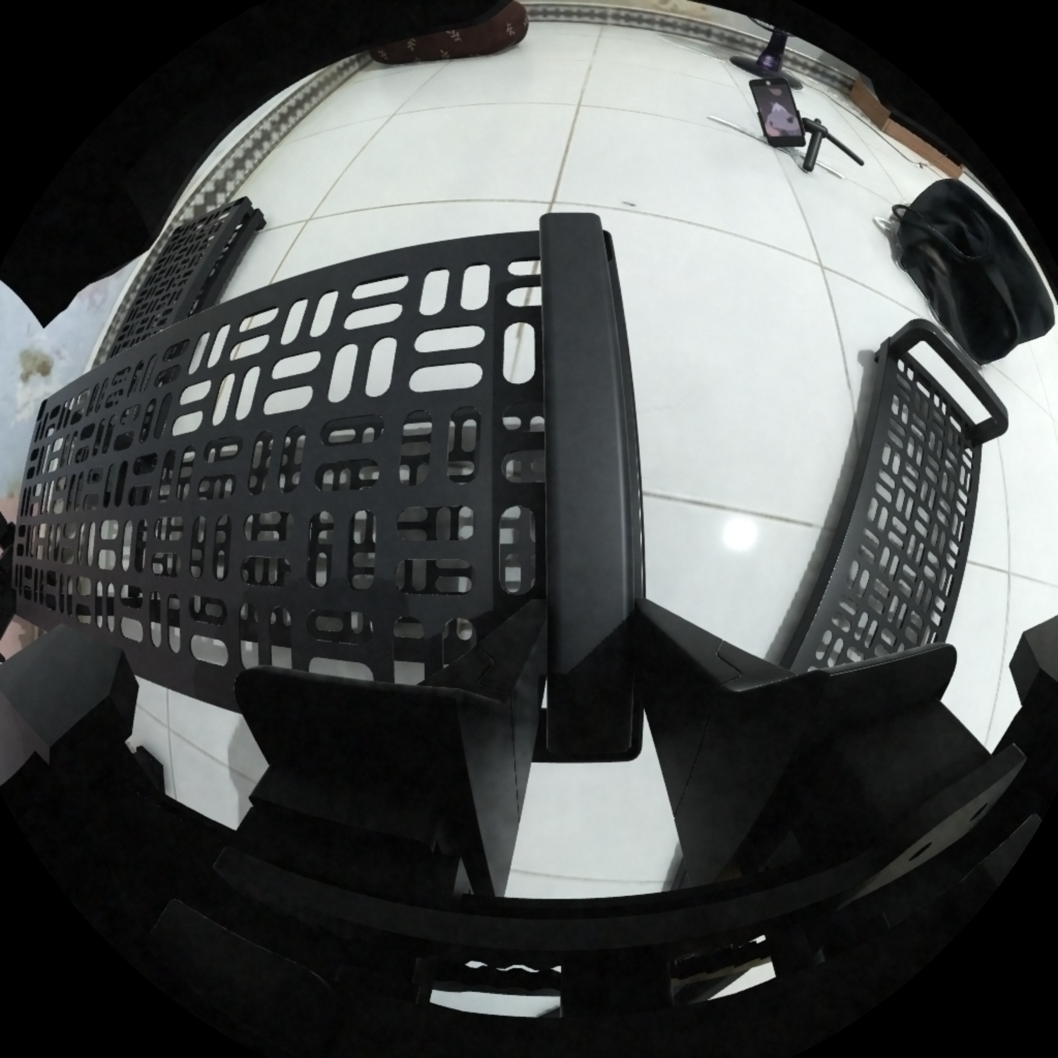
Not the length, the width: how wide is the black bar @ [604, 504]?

22 millimeters

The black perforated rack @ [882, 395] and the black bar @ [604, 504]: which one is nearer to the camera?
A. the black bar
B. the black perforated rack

A. the black bar

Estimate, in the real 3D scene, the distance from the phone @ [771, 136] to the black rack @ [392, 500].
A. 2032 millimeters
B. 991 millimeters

B. 991 millimeters

